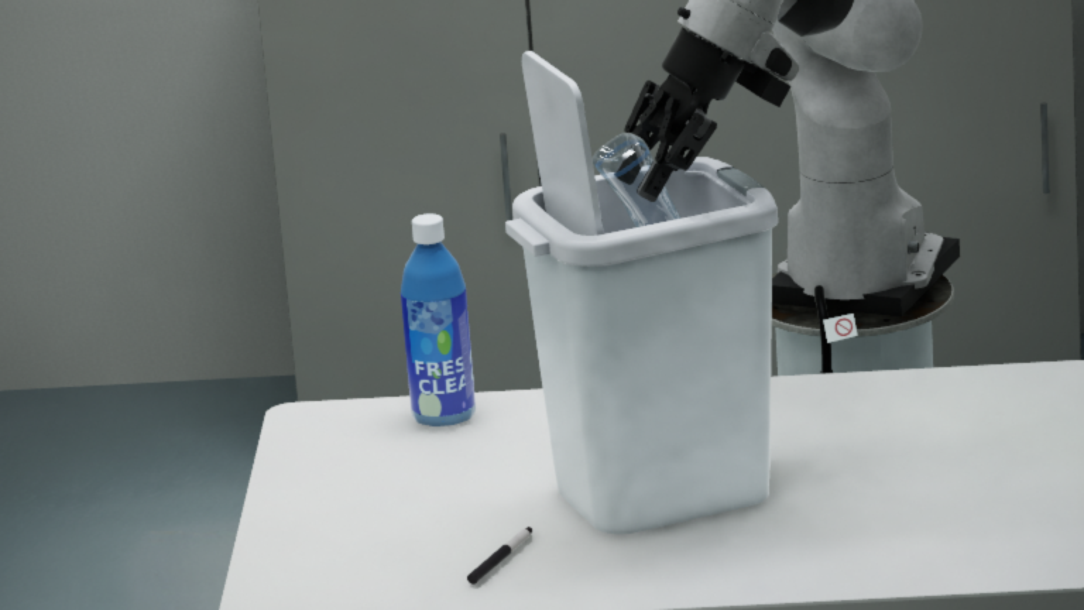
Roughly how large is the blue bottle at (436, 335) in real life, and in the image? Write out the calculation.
Actual size ≈ 20.7 cm
Edges: (429, 244), (444, 426)
Size in pixels = √((444 - 429)² + (426 - 244)²) = 183 px
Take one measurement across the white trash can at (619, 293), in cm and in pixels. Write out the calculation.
Actual size ≈ 25.1 cm
Edges: (529, 291), (771, 298)
Size in pixels = √((771 - 529)² + (298 - 291)²) = 242 px
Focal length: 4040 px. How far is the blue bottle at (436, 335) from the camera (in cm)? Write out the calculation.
Distance from the camera = focal length × actual size / size in pixels = 4040 × 20.7 / 183 = 457.0 cm
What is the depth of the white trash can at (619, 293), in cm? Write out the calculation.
Distance from the camera = focal length × actual size / size in pixels = 4040 × 25.1 / 242 = 419.0 cm
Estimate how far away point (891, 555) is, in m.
4.087
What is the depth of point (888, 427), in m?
4.393
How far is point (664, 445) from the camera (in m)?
4.156
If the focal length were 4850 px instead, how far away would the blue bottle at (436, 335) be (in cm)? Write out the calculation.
Distance from the camera = focal length × actual size / size in pixels = 4850 × 20.7 / 183 = 548.6 cm
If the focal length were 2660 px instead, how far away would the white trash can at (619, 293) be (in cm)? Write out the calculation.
Distance from the camera = focal length × actual size / size in pixels = 2660 × 25.1 / 242 = 275.9 cm
